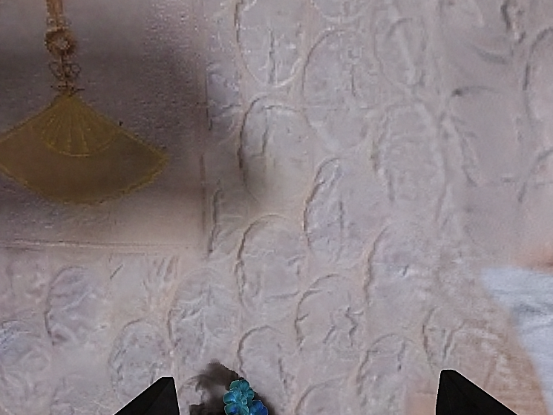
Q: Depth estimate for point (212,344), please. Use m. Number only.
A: 0.196
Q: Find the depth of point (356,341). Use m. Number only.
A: 0.192
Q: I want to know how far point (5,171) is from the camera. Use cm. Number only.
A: 19.2
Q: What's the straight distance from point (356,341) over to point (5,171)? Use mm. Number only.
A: 161
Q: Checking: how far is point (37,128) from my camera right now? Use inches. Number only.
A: 7.4
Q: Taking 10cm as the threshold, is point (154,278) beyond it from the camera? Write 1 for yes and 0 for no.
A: 1
